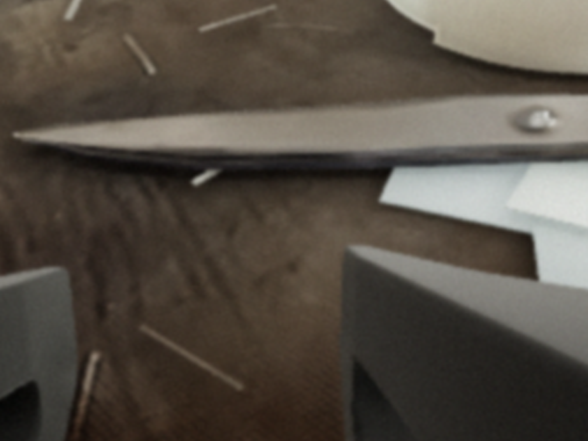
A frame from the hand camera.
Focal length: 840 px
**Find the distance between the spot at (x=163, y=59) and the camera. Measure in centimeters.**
24.9 centimeters.

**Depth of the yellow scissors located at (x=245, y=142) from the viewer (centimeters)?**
20.2 centimeters.

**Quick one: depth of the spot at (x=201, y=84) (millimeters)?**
237 millimeters.

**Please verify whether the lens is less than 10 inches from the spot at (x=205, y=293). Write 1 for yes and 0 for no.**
1

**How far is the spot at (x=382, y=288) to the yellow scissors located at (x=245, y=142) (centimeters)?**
14.2 centimeters.

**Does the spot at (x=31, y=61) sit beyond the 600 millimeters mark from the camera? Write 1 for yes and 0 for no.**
0

